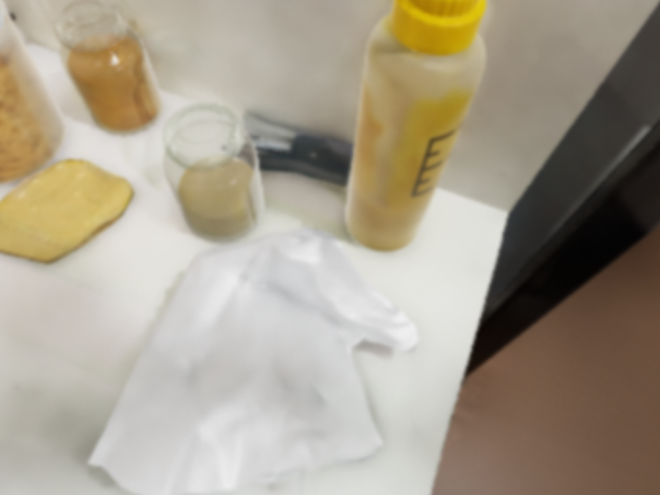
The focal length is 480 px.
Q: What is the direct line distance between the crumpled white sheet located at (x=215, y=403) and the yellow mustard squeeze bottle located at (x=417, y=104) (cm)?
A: Around 24.7 centimeters.
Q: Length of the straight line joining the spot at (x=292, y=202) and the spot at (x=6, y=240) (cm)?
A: Around 27.6 centimeters.
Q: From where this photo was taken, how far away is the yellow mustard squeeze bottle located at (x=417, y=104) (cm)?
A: Around 29.9 centimeters.
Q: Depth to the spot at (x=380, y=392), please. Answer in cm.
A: Around 41.8 centimeters.
